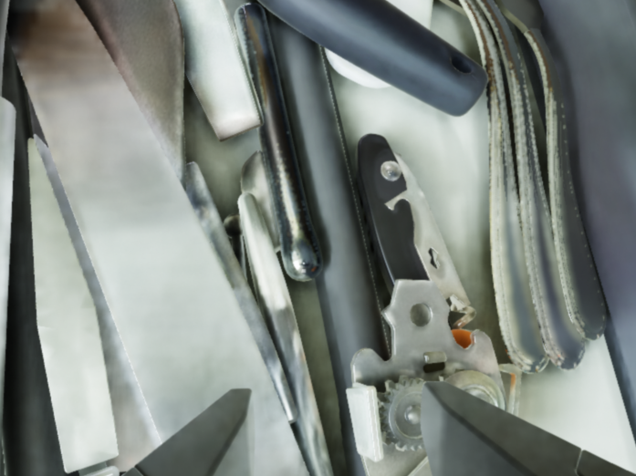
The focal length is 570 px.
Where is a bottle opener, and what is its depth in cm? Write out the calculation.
Position in the image: (389, 179)
Endpoints: (374, 249), (435, 221)
Span in pixels = sqrt((435 - 374)^2 + (249 - 221)^2) = 67 px
Real span ≈ 2.4 cm
Distance from the camera = focal length * real span / span in pixels = 570 * 2.4 / 67 = 20.4 cm
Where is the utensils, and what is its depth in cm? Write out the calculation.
Position in the image: (203, 355)
Endpoints: (89, 257), (196, 214)
Span in pixels = sqrt((196 - 89)^2 + (257 - 214)^2) = 115 px
Real span ≈ 3.6 cm
Distance from the camera = focal length * real span / span in pixels = 570 * 3.6 / 115 = 17.8 cm
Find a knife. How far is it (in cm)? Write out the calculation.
Position in the image: (67, 315)
Endpoints: (38, 150), (91, 465)
Span in pixels = sqrt((91 - 38)^2 + (465 - 150)^2) = 319 px
Real span ≈ 9.6 cm
Distance from the camera = focal length * real span / span in pixels = 570 * 9.6 / 319 = 17.2 cm
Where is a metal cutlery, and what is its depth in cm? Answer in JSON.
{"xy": [516, 305], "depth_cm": 20.3}
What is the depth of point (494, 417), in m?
0.086
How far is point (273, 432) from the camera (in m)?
0.180
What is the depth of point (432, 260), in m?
0.202
